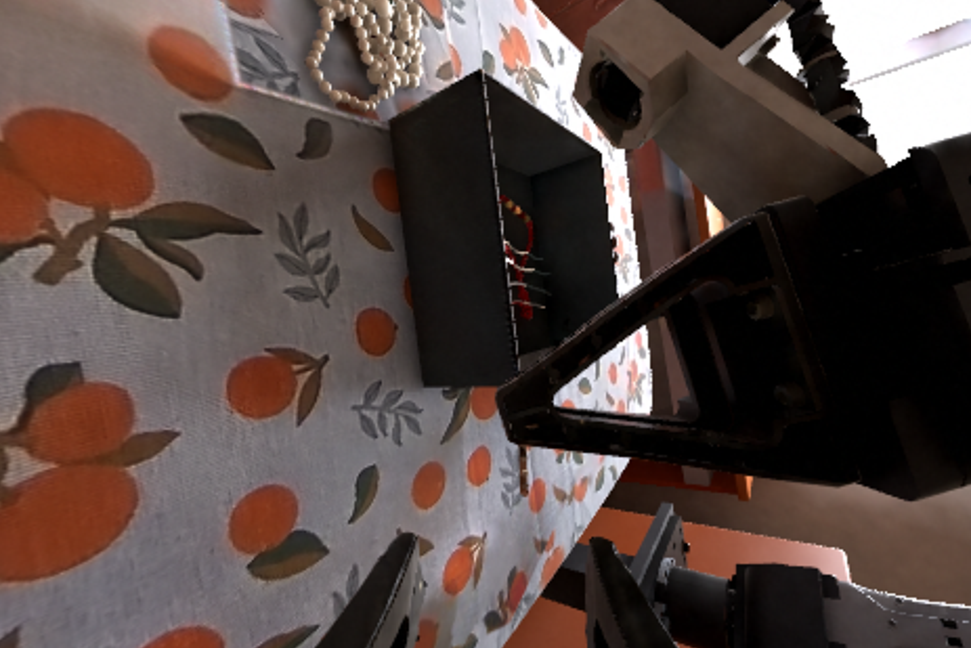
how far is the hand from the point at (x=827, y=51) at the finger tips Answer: 16.0 centimetres
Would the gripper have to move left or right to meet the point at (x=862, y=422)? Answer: Right
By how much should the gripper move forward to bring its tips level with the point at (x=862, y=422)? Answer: 0.8 centimetres
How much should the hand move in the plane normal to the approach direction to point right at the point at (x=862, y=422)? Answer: 7.4 centimetres to the right, 3.1 centimetres up
